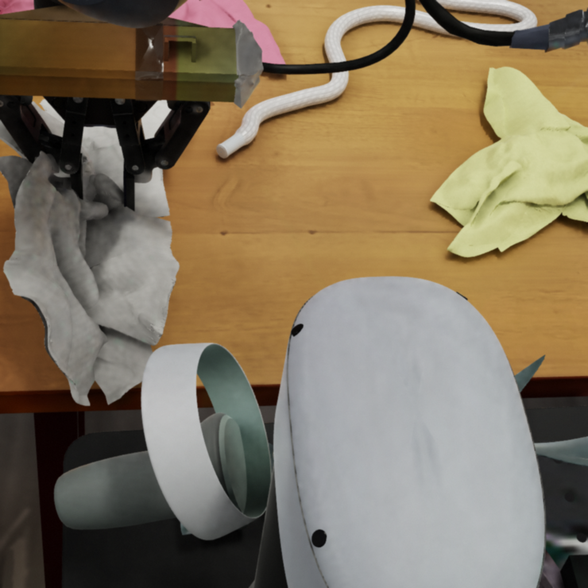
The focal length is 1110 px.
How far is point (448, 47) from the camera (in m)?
1.018
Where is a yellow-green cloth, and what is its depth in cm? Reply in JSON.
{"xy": [532, 166], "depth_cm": 85.6}
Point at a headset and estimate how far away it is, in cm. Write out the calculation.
Pixel: (390, 429)
Opposite edges: (274, 432), (531, 432)
Apparent size = 531 − 274 = 257 px
Actual size ≈ 9.9 cm
Depth = focal length × actual size / apparent size = 1110 × 9.9 / 257 = 42.8 cm
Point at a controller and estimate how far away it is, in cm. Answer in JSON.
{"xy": [209, 476], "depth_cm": 48.8}
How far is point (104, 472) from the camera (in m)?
0.548
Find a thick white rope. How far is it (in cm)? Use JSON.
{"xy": [267, 112], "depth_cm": 90.6}
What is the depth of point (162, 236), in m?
0.722
